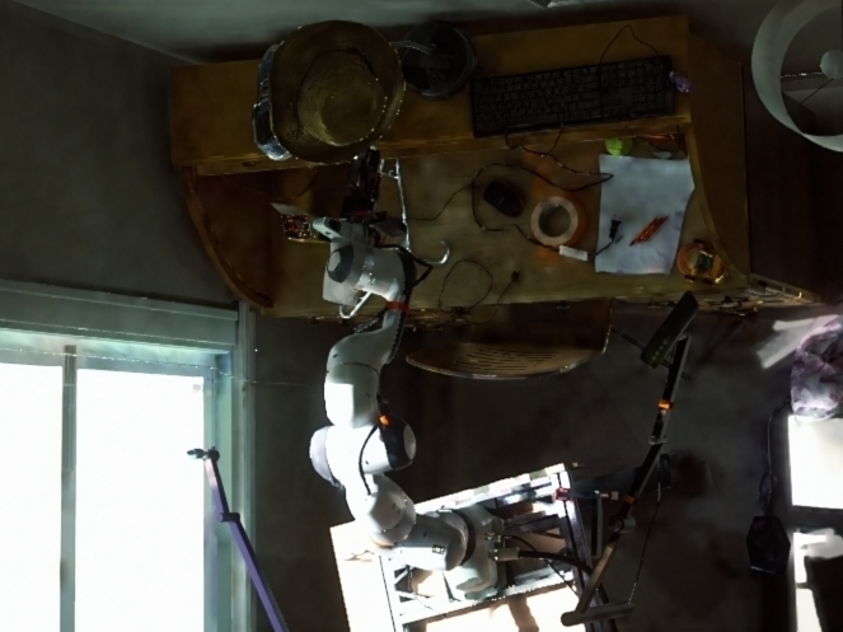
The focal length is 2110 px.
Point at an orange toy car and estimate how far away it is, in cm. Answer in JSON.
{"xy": [698, 265], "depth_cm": 479.3}
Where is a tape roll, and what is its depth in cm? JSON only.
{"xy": [535, 221], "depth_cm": 491.8}
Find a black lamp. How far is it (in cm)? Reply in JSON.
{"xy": [424, 48], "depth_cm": 451.0}
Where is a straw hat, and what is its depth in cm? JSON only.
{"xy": [340, 97], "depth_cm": 424.4}
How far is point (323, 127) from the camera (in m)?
4.241
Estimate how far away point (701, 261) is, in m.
4.773
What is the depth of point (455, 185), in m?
5.053
